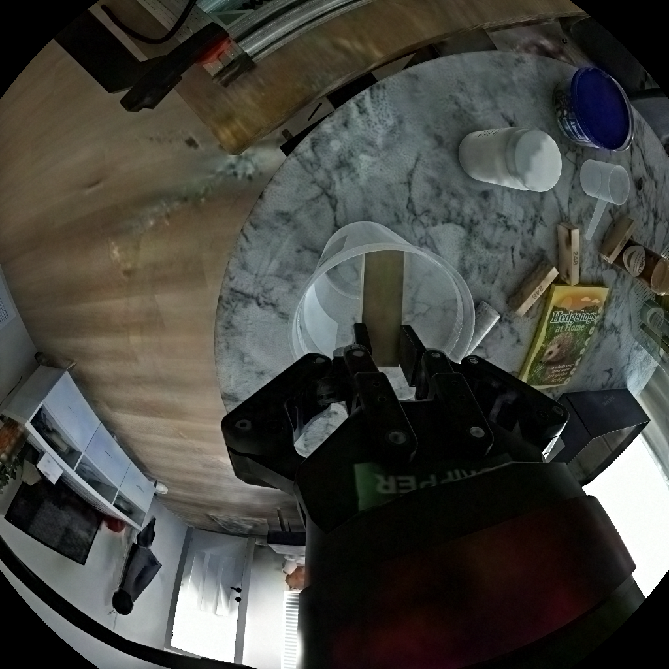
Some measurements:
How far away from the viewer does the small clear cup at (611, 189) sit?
188 mm.
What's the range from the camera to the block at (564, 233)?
234 mm.
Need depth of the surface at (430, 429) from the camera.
84 mm.
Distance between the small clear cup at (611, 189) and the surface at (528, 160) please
216 mm.
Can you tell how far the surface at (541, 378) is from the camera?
370 mm.
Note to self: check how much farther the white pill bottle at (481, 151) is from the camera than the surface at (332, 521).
118 mm.
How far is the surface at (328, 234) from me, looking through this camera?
264 mm.
